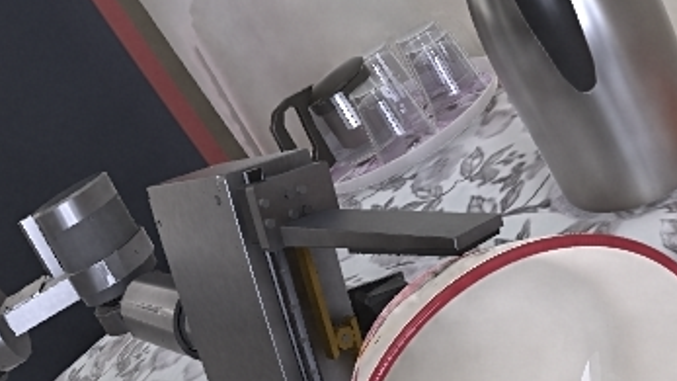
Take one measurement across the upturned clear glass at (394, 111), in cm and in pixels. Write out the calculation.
Actual span ≈ 6.8 cm
Edge pixels: (362, 130), (416, 99)
Span in pixels = √((416 - 362)² + (130 - 99)²) = 62 px
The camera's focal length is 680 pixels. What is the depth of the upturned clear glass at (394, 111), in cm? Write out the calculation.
Distance = focal length × actual span / span in pixels = 680 × 6.8 / 62 = 74.6 cm
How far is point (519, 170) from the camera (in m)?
0.592
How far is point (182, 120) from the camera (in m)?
1.009
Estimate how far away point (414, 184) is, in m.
0.696
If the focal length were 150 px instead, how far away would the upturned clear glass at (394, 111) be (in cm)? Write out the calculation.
Distance = focal length × actual span / span in pixels = 150 × 6.8 / 62 = 16.5 cm
